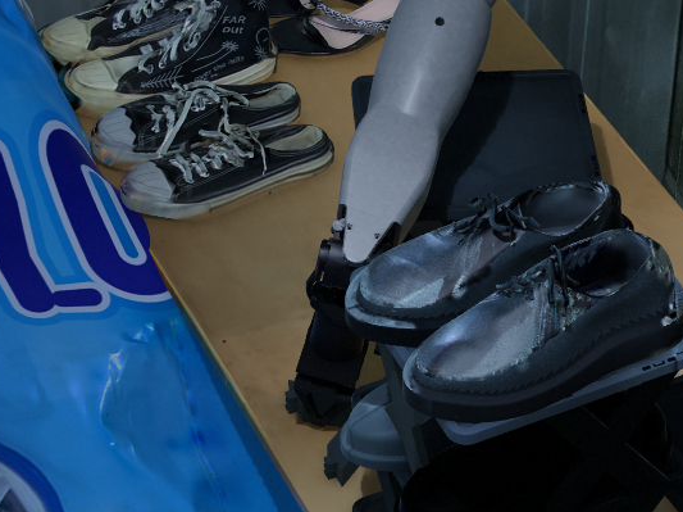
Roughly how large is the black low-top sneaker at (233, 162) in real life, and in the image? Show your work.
True span ≈ 26.2 cm
Edge pixels: (125, 206), (321, 128)
Span in the image = √((321 - 125)² + (206 - 128)²) = 211 px
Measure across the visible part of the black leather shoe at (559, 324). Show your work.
True span ≈ 28.2 cm
Edge pixels: (403, 397), (673, 272)
Span in the image = √((673 - 403)² + (397 - 272)²) = 298 px
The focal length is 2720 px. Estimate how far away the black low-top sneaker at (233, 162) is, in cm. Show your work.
Depth = focal length × true span / span in the image = 2720 × 26.2 / 211 = 337.7 cm
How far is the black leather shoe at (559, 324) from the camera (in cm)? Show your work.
Depth = focal length × true span / span in the image = 2720 × 28.2 / 298 = 257.4 cm
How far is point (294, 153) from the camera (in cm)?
325.8
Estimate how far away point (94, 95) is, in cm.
334.6
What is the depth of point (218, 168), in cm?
322.9
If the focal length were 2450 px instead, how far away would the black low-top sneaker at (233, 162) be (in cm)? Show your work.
Depth = focal length × true span / span in the image = 2450 × 26.2 / 211 = 304.2 cm
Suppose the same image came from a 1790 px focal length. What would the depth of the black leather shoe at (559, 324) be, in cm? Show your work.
Depth = focal length × true span / span in the image = 1790 × 28.2 / 298 = 169.4 cm
